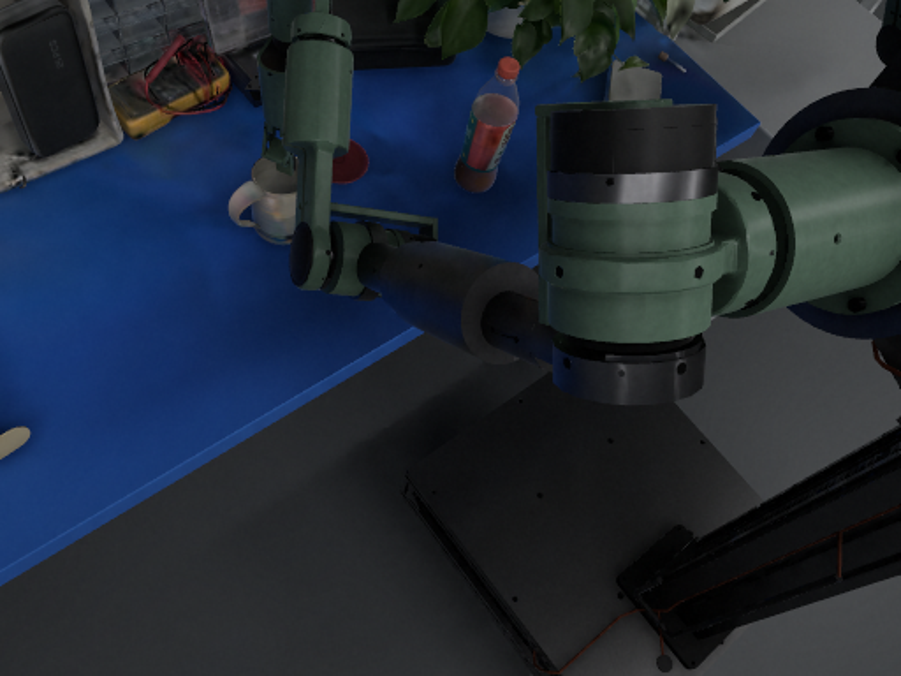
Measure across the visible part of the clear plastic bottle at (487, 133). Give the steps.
Physical size ≈ 6.2 cm
Edges: (466, 126), (508, 140)
Size in pixels = √((508 - 466)² + (140 - 126)²) = 44 px
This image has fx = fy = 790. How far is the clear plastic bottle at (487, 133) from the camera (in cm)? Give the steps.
Distance = focal length · physical size / size in pixels = 790 · 6.2 / 44 = 111.3 cm
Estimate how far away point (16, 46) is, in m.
0.921
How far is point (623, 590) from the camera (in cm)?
137.3
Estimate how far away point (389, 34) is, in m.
1.241
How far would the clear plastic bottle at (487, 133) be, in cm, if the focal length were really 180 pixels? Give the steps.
Distance = focal length · physical size / size in pixels = 180 · 6.2 / 44 = 25.4 cm
